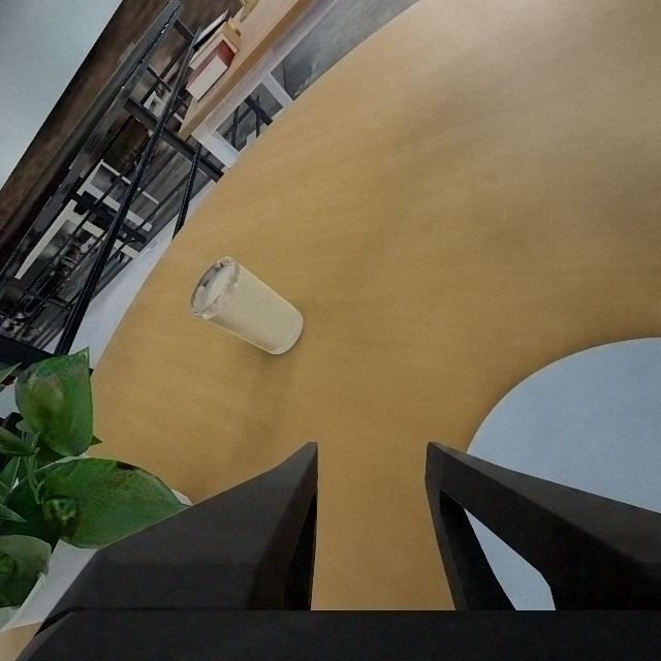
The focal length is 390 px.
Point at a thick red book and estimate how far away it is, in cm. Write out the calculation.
Pixel: (220, 55)
Edge pixels: (190, 92), (230, 47)
Apparent size = √((230 − 190)² + (92 − 47)²) = 60 px
Real size ≈ 18.8 cm
Distance = focal length × real size / apparent size = 390 × 18.8 / 60 = 122.2 cm
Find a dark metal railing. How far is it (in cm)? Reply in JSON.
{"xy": [68, 150], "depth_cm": 119.0}
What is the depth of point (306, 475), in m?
0.08
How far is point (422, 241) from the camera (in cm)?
30.8
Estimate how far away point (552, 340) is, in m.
0.21
